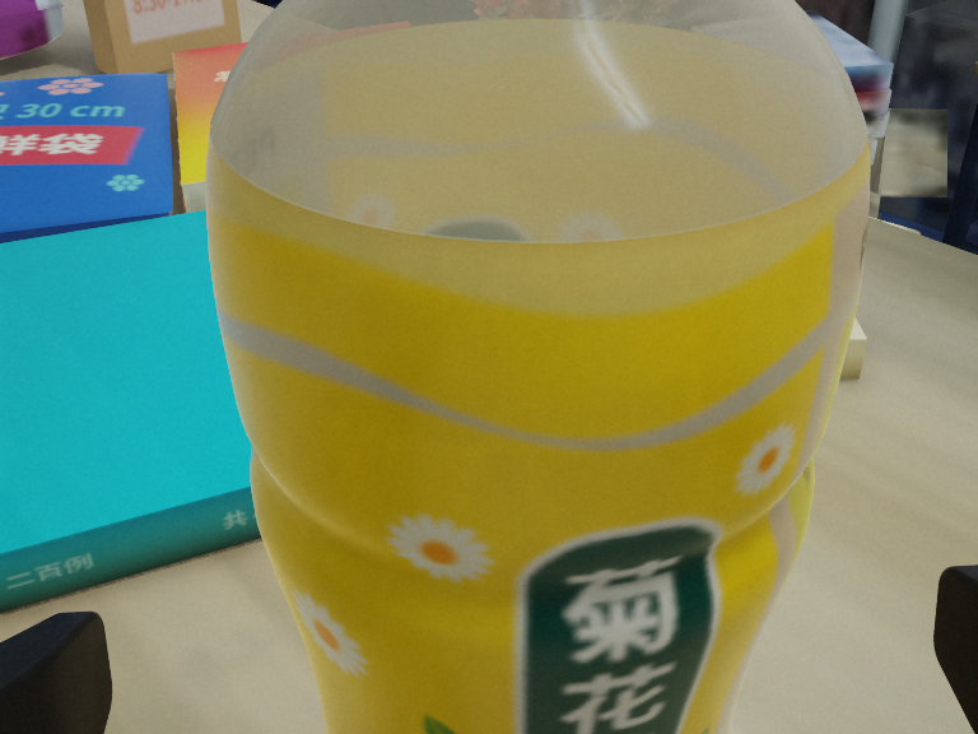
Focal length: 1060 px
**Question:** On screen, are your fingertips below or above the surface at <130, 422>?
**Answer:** Below

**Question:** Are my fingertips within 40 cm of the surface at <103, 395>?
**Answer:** Yes

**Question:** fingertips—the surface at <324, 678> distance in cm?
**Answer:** 2.5

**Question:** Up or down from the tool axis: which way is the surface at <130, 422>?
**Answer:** down

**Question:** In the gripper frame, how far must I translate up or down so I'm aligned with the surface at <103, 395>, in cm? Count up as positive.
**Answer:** -4.3

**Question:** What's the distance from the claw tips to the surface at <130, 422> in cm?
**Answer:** 24.7

